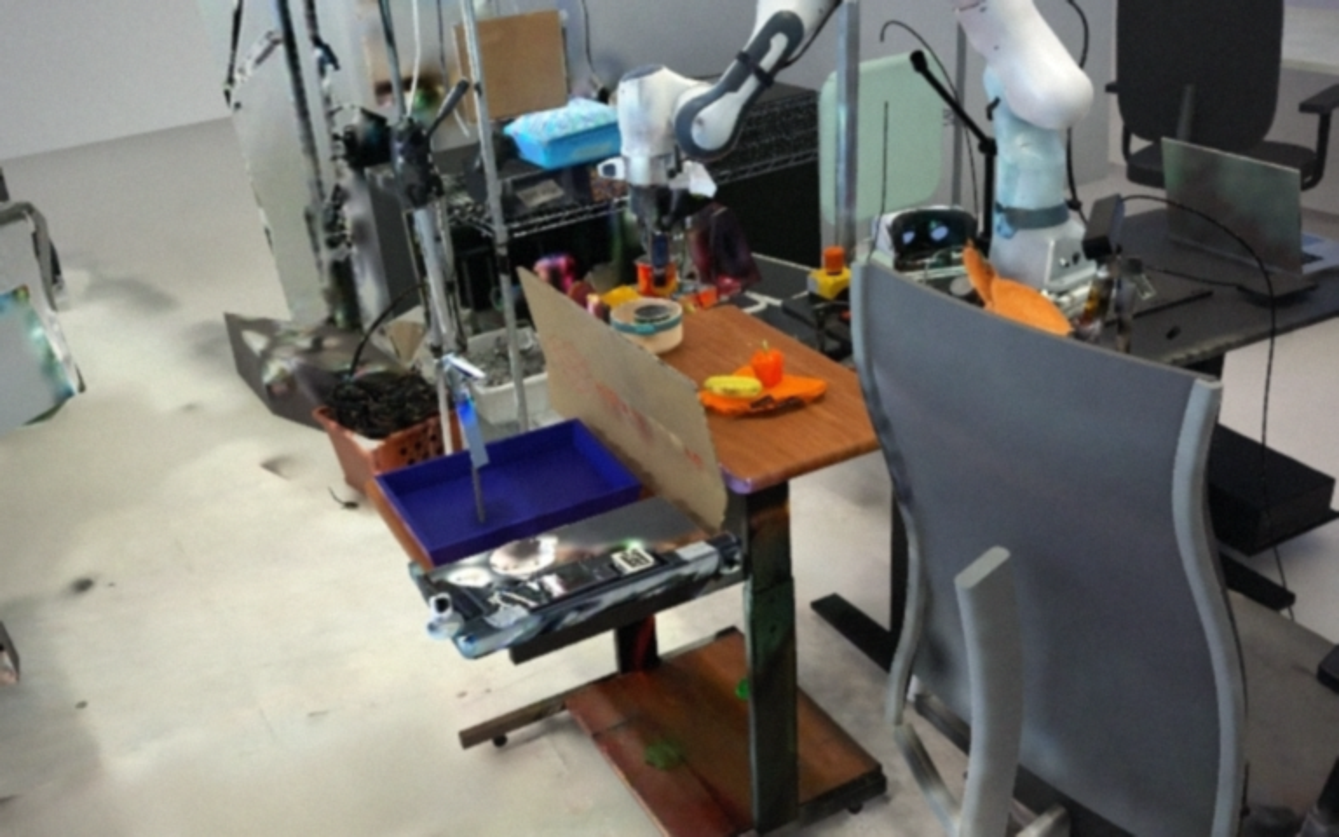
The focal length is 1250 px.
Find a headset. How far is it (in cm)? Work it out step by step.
Location: (914, 224)
Opposite edges: (877, 241), (976, 222)
Span in the image = √((976 − 877)² + (241 − 222)²) = 101 px
Physical span ≈ 18.3 cm
Distance from the camera = focal length × physical span ÷ span in the image = 1250 × 18.3 ÷ 101 = 226.5 cm
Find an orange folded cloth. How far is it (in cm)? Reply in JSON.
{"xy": [794, 386], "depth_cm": 194.6}
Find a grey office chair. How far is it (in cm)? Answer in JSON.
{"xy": [1013, 649], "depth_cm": 138.9}
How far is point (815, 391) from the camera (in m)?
1.940
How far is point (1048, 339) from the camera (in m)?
1.157
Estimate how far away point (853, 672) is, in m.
2.519
